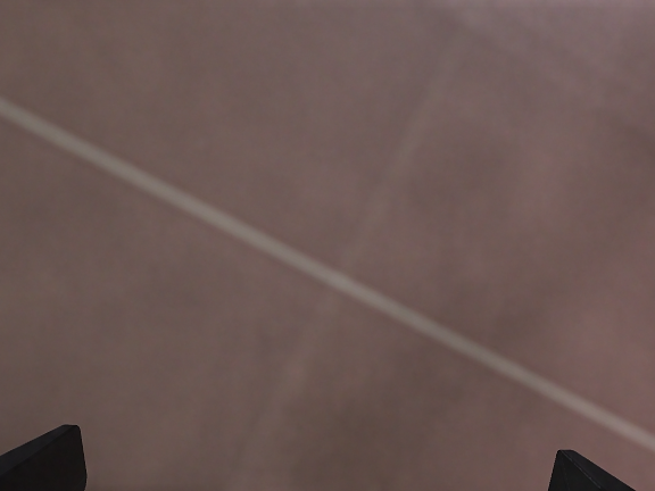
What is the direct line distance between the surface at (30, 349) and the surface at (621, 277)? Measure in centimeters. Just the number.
27.7
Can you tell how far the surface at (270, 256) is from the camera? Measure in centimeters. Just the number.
26.7
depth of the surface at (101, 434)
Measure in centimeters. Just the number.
25.1
